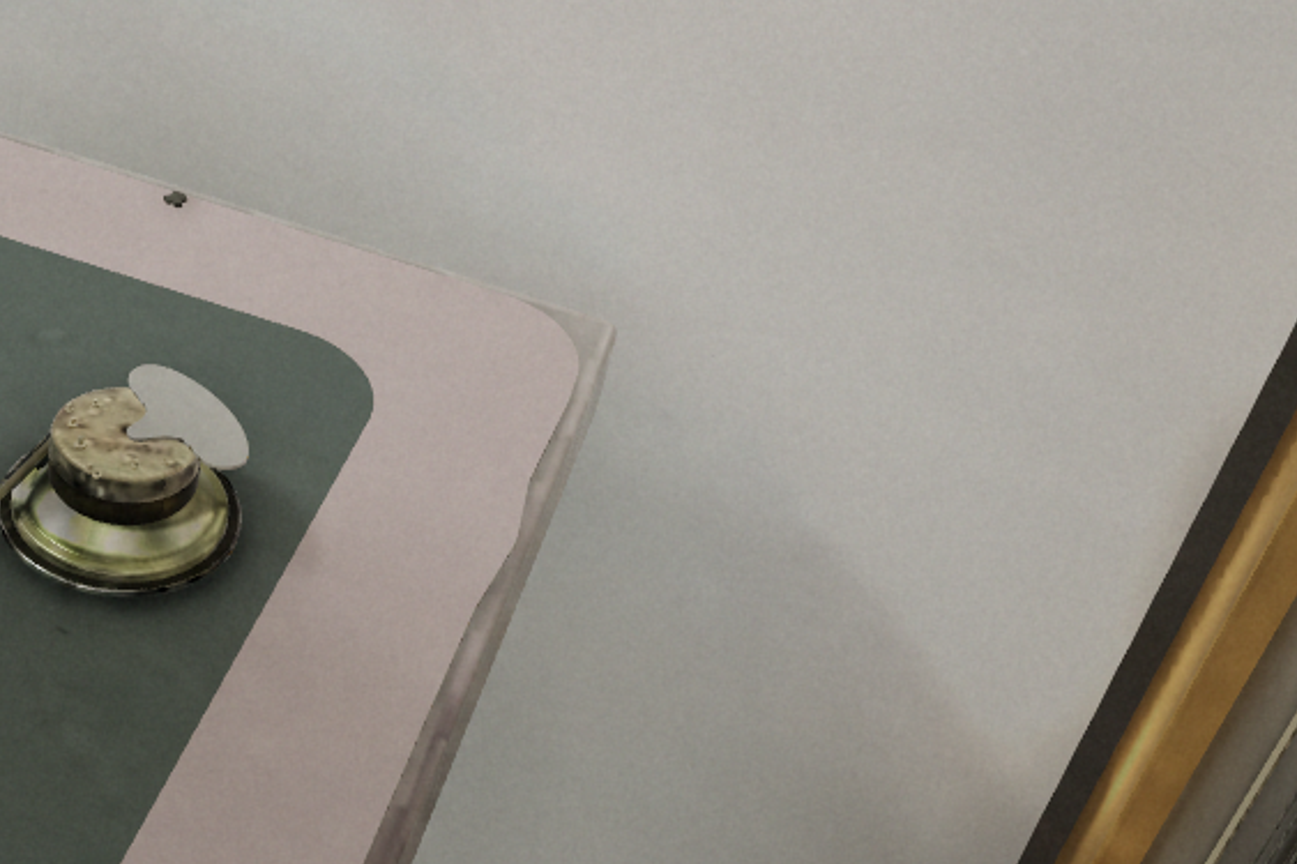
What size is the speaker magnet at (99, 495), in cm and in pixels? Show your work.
Actual span ≈ 5.6 cm
Opposite edges: (39, 442), (195, 582)
Span in pixels = √((195 - 39)² + (582 - 442)²) = 210 px
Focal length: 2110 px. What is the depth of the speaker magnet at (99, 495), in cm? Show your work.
Depth = focal length × actual span / span in pixels = 2110 × 5.6 / 210 = 56.3 cm
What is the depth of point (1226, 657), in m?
0.703
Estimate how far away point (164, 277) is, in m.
0.645
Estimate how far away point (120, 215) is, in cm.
66.5
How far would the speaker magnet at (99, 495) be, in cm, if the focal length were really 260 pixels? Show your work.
Depth = focal length × actual span / span in pixels = 260 × 5.6 / 210 = 6.9 cm
